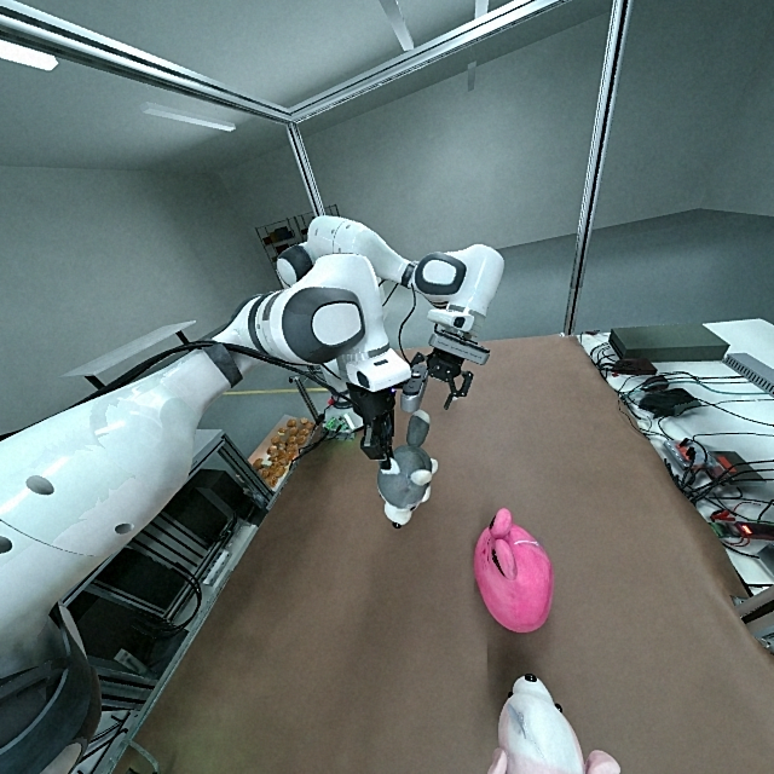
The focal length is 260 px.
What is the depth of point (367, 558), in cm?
71.3
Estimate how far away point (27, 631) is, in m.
0.18
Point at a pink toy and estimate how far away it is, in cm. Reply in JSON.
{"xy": [497, 558], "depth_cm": 48.3}
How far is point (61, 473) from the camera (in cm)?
16.4
